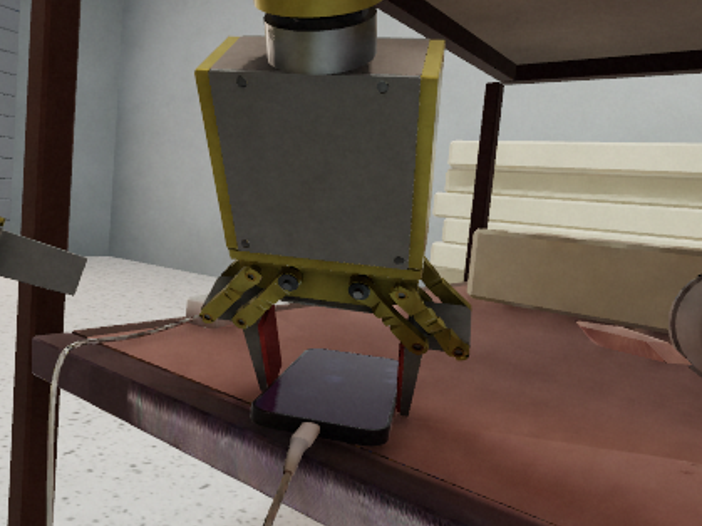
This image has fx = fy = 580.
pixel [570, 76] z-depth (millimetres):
1040
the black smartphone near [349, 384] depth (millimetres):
360
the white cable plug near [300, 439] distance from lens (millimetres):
272
